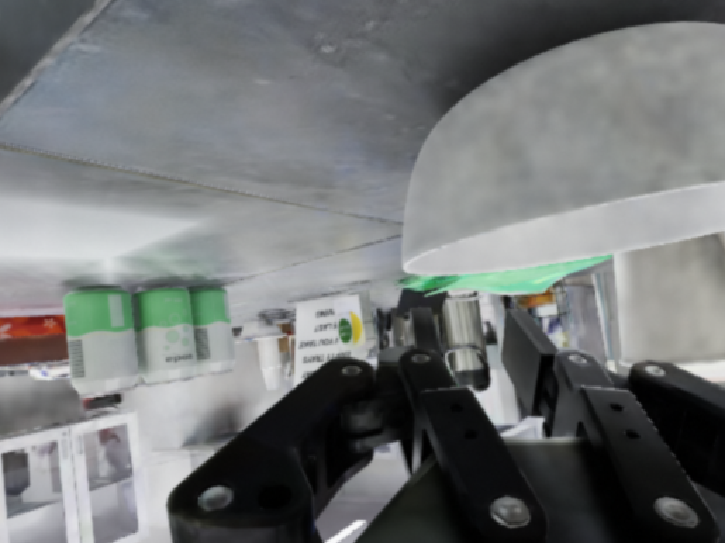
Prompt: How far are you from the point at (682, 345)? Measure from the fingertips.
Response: Roughly 230 millimetres.

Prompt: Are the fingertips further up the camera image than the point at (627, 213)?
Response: No.

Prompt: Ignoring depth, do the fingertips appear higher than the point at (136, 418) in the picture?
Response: Yes.

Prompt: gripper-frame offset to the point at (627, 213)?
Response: Right by 112 millimetres, up by 23 millimetres and forward by 112 millimetres.

